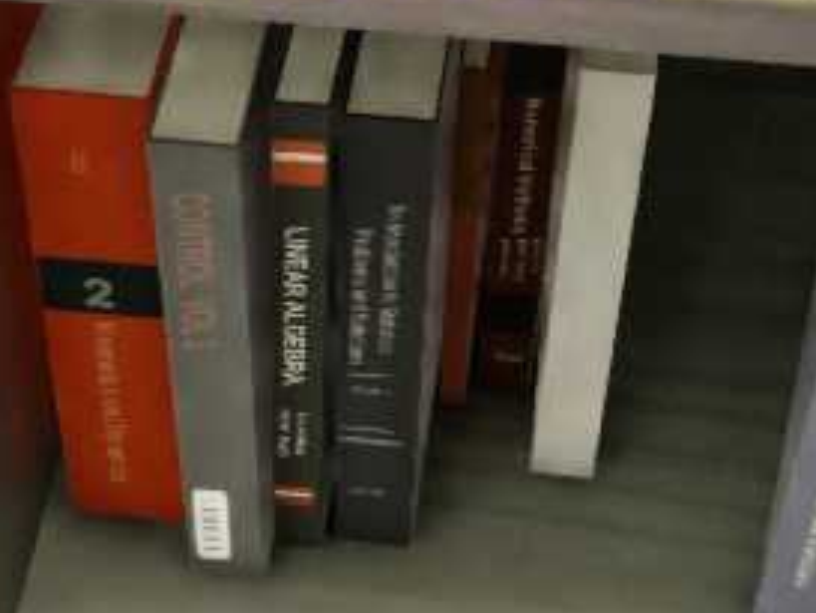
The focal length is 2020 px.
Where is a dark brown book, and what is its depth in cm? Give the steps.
Location: (536, 67)
Edges: (490, 213), (549, 220)
Size in pixels = √((549 − 490)² + (220 − 213)²) = 59 px
Real size ≈ 2.2 cm
Depth = focal length × real size / size in pixels = 2020 × 2.2 / 59 = 75.3 cm
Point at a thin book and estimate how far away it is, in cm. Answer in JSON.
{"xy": [473, 76], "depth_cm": 71.3}
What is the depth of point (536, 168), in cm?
75.4
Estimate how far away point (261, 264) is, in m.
0.697
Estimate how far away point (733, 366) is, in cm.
85.5
